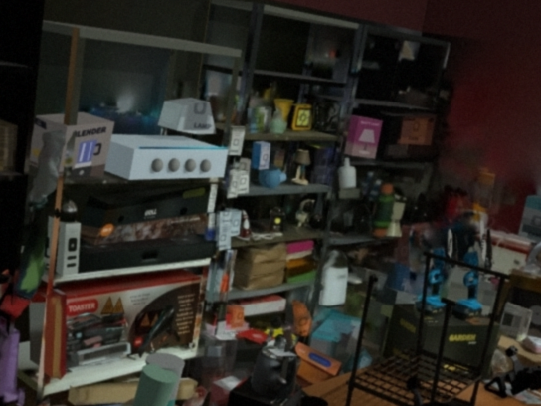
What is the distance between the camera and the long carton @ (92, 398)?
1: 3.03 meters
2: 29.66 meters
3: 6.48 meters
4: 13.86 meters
1

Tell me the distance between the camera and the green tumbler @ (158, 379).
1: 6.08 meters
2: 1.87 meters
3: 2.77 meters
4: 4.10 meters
2

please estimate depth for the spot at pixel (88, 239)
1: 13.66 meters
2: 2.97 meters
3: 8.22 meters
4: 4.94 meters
2

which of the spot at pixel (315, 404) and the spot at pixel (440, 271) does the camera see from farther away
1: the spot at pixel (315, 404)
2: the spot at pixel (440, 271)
2

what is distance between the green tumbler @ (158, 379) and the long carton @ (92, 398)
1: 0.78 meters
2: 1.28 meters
2

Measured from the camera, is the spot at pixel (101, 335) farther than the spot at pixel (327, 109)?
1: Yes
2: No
2

